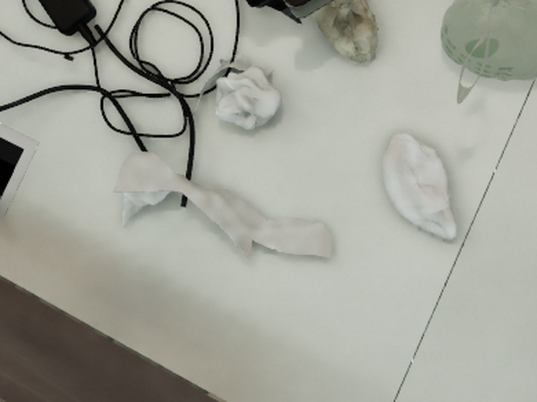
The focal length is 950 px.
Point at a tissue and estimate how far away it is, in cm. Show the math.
Position in the image: (423, 193)
Edge pixels: (407, 133), (424, 229)
Size in the image = √((424 - 407)² + (229 - 133)²) = 97 px
Real size ≈ 10.6 cm
Distance = focal length · real size / size in the image = 950 · 10.6 / 97 = 103.8 cm
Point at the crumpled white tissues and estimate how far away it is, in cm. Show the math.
Position in the image: (142, 174)
Edge pixels: (115, 185), (331, 236)
Size in the image = √((331 - 115)² + (236 - 185)²) = 222 px
Real size ≈ 25.0 cm
Distance = focal length · real size / size in the image = 950 · 25.0 / 222 = 107.0 cm
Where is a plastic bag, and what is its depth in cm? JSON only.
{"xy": [507, 18], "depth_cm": 93.4}
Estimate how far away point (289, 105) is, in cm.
111.6
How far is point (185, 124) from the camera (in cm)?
113.3
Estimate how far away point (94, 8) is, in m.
1.192
